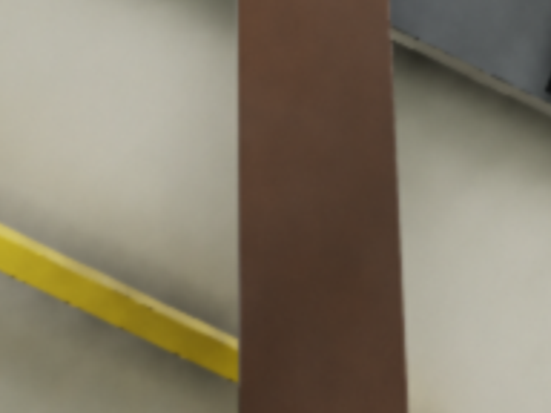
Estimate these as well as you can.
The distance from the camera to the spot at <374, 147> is 13 cm.
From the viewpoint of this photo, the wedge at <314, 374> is 12 cm away.
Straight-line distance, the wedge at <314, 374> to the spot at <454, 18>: 9 cm.
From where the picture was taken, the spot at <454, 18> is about 17 cm away.
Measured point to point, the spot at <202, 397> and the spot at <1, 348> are 4 cm apart.
